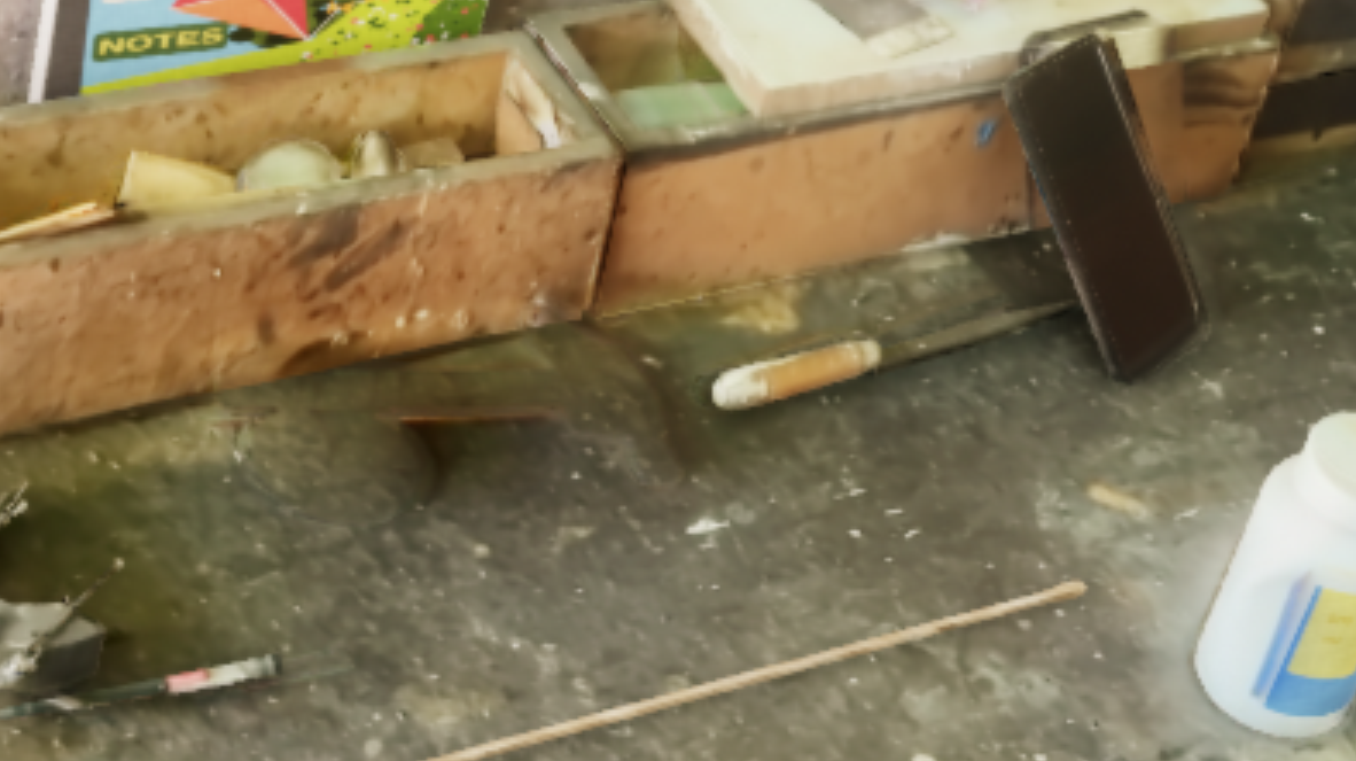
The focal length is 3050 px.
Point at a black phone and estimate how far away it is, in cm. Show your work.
Location: (1134, 335)
Edges: (1052, 52), (1171, 364)
Apparent span = sqrt((1171 - 1052)**2 + (364 - 52)**2) = 334 px
Physical span ~ 17.4 cm
Distance from the camera = focal length * physical span / apparent span = 3050 * 17.4 / 334 = 158.9 cm
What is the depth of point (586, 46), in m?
1.540
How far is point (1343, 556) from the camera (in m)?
1.298
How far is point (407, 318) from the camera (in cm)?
145.8
